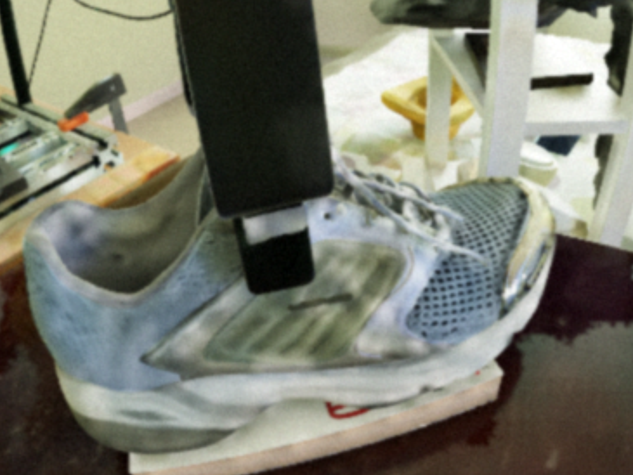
From the viewpoint of this photo, pixel (623, 432) is 0.195 metres away.
The distance from the grey shoe located at (136, 323) to pixel (274, 146) is 0.101 metres.
Pixel (515, 32) lies at roughly 0.341 metres from the camera.
Looking through the camera, the grey shoe located at (136, 323) is about 0.166 metres away.
Of the pair pixel (363, 351) and pixel (274, 146), the one farther out is pixel (363, 351).
Between pixel (448, 247) and pixel (177, 293), the greater distance from the camera belongs to pixel (448, 247).
